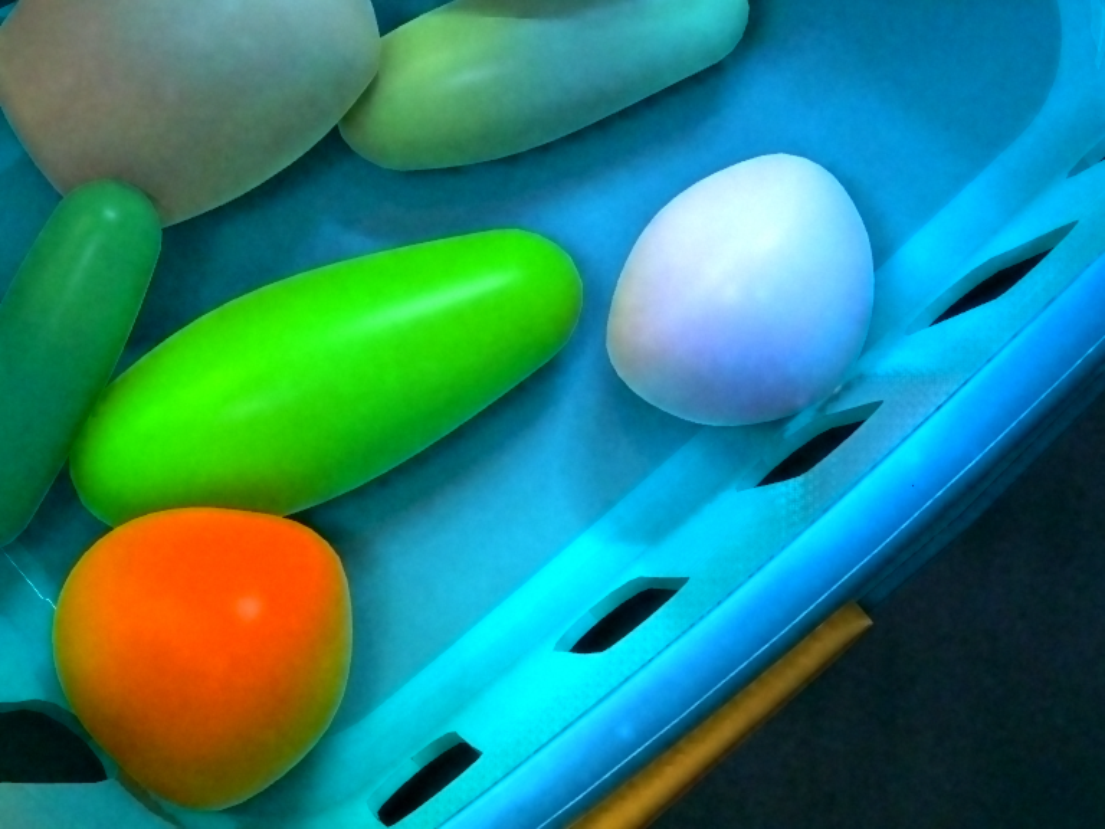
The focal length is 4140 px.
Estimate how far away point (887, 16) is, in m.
0.589
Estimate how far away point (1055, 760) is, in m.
0.567
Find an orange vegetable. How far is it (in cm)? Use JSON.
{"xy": [264, 606], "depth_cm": 53.3}
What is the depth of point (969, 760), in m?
0.568
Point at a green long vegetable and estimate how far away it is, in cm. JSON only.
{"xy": [315, 347], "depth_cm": 55.1}
